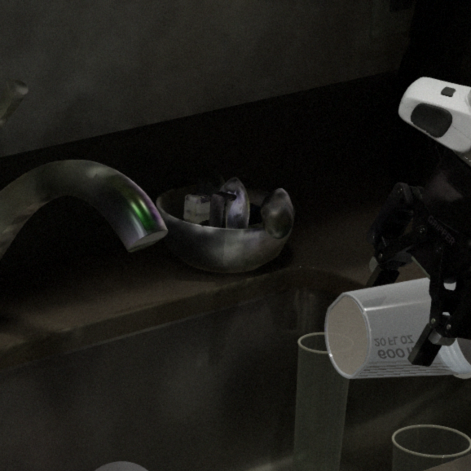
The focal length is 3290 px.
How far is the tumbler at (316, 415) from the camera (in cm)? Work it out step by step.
True size ≈ 4.4 cm
Endpoints: (295, 415), (344, 417)
Size in pixels = √((344 - 295)² + (417 - 415)²) = 49 px
Depth = focal length × true size / size in pixels = 3290 × 4.4 / 49 = 295.4 cm
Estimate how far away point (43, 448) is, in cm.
281.0
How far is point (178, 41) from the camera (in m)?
3.017
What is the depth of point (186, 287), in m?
2.918
